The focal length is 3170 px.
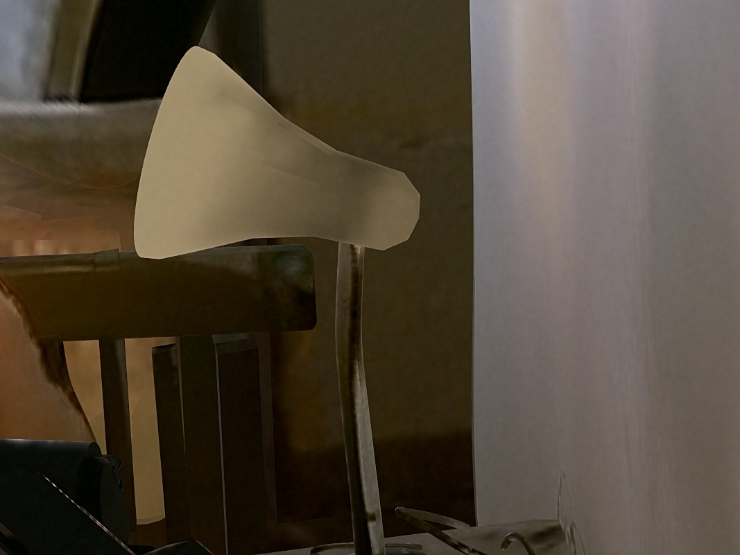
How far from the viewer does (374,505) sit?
2.315 metres

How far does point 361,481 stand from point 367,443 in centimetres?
3.1

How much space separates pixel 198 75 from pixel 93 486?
33.9 cm

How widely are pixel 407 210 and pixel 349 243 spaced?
0.047 m

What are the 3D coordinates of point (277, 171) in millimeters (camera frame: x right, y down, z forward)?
(-61, -70, 2100)

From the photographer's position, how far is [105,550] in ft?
5.850

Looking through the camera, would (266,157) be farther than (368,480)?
No

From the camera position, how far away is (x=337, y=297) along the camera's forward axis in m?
2.230

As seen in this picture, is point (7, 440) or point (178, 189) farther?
point (178, 189)

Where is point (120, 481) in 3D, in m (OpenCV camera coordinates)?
(-0.160, 0.131, 2.036)

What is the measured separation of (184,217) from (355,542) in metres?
0.358

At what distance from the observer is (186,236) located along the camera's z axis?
2.113 m

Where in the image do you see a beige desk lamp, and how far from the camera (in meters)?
(188,198), 2.089 meters

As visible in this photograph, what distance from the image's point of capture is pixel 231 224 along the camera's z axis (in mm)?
2111

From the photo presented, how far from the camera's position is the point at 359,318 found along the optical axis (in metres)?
2.237

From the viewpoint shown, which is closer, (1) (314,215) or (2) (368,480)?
(1) (314,215)

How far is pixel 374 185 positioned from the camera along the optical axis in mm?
2105

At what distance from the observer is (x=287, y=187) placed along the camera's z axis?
2102mm
